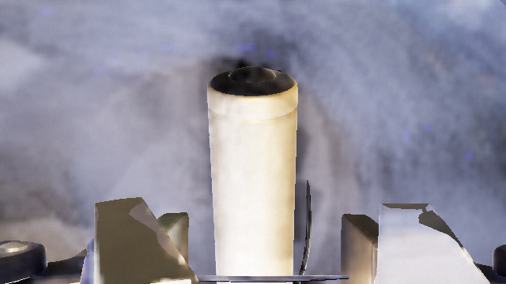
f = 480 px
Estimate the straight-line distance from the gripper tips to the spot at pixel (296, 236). about 2.0 centimetres
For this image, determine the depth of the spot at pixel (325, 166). about 14.8 centimetres
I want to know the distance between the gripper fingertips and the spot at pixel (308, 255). about 2.6 centimetres
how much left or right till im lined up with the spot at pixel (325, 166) 1.9 centimetres to the right
